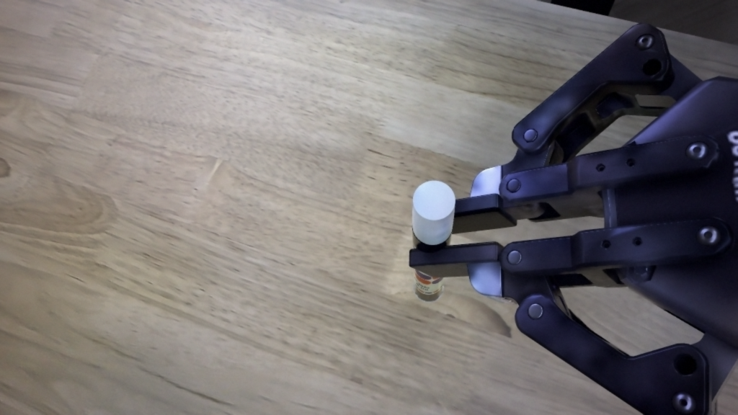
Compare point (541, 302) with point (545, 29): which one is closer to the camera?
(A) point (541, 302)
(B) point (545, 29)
A
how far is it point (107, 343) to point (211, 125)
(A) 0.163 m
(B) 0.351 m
A
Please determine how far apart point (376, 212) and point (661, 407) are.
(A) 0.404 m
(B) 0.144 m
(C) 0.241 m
C
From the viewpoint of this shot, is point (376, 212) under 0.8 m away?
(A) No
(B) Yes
B
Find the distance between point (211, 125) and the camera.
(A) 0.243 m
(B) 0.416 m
B
